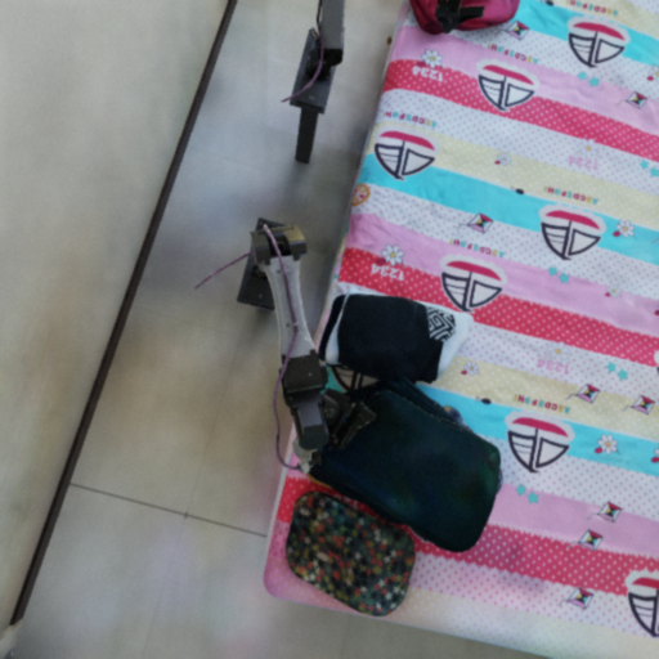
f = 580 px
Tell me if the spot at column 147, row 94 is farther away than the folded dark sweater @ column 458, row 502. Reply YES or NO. YES.
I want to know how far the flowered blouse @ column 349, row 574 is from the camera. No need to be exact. 4 ft.
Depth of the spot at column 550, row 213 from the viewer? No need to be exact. 5 ft.
